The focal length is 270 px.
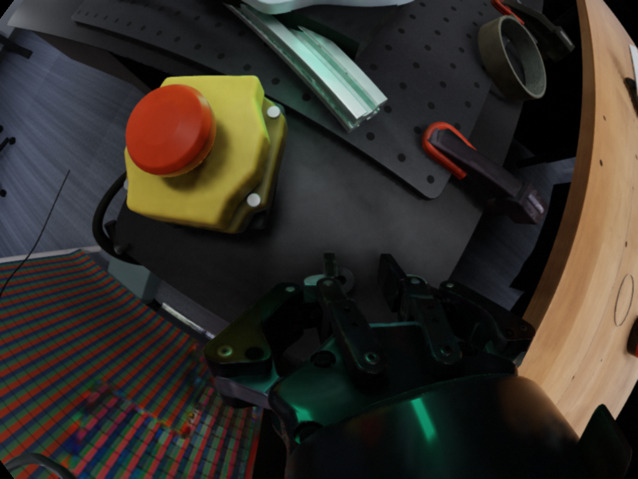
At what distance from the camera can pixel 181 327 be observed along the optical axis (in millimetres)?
1016

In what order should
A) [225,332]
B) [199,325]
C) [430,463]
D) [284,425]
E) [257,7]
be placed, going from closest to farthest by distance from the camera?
1. [430,463]
2. [284,425]
3. [225,332]
4. [257,7]
5. [199,325]

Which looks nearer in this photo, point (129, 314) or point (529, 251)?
point (129, 314)

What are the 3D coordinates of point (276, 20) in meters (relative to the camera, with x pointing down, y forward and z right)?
(-0.143, 0.132, -0.028)

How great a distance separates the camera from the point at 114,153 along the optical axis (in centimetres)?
95.3

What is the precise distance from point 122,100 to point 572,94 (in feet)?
6.422

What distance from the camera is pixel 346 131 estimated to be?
0.165 m

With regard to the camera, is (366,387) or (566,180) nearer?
(366,387)

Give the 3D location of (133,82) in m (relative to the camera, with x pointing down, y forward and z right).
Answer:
(-0.245, 0.294, -0.290)

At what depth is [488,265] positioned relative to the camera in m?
1.080

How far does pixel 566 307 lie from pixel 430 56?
27.1cm

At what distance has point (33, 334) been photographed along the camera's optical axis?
0.359 meters

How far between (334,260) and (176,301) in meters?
1.080

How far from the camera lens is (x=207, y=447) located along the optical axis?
47.0 centimetres

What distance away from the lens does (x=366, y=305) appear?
186mm

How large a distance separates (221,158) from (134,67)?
291 mm

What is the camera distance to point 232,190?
0.384 ft
